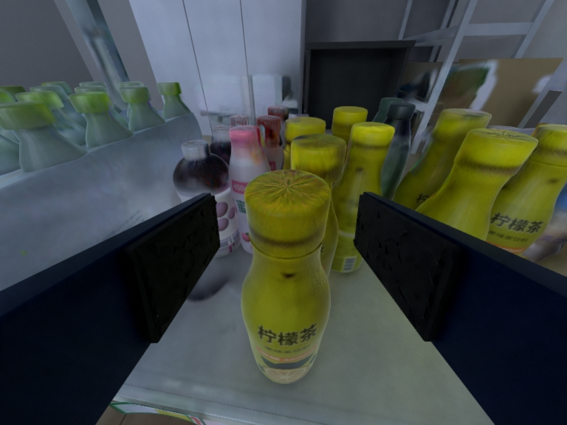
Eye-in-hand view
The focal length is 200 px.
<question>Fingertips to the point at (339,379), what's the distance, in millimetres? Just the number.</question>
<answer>206</answer>
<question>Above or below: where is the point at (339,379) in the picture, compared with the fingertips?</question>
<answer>below</answer>
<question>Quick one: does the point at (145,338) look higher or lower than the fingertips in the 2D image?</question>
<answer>lower</answer>
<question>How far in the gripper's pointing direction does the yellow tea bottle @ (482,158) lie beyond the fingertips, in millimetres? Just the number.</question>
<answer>79</answer>
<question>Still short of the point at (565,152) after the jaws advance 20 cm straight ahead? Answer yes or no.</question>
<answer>no</answer>
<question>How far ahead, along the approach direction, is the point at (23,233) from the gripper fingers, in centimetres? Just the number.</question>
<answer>3.7</answer>
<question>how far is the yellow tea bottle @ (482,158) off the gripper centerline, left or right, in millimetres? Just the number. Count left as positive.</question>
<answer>-158</answer>
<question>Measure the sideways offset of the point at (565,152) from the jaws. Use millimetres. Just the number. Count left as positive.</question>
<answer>-254</answer>
